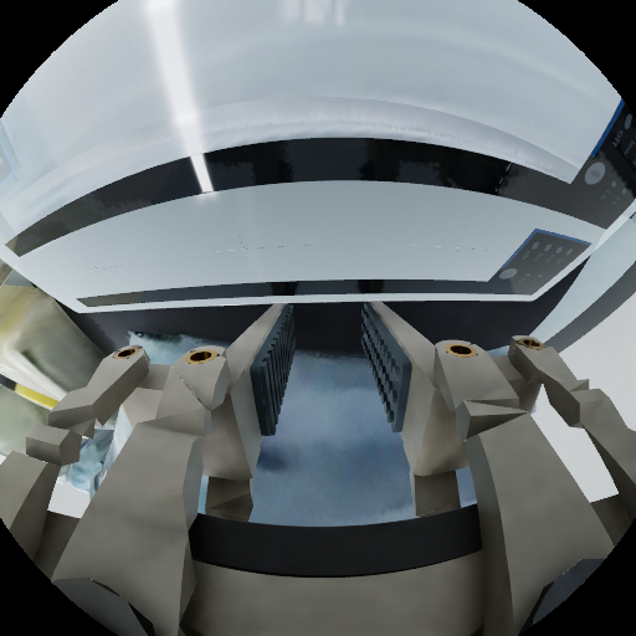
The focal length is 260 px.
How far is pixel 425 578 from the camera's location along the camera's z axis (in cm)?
1.1

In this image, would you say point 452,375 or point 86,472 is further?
point 86,472

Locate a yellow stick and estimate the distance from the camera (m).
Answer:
[41,398], 0.095 m

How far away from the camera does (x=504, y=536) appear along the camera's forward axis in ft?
0.033

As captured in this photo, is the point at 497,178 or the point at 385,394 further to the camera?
the point at 385,394

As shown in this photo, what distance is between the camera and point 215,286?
0.087 metres

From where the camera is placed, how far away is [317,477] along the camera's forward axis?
75 mm

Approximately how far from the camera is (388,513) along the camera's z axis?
65 millimetres

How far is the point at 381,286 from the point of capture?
0.088m

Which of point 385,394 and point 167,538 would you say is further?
point 385,394

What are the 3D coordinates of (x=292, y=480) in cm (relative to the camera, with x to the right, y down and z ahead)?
(-0.8, 5.3, 7.4)

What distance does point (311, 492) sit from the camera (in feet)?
0.230

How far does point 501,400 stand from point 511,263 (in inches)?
2.70

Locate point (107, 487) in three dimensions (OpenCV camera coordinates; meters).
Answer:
(-0.019, 0.015, 0.014)

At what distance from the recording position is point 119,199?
0.045 meters

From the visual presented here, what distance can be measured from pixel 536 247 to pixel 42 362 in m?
0.224

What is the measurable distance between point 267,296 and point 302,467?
2.49 inches
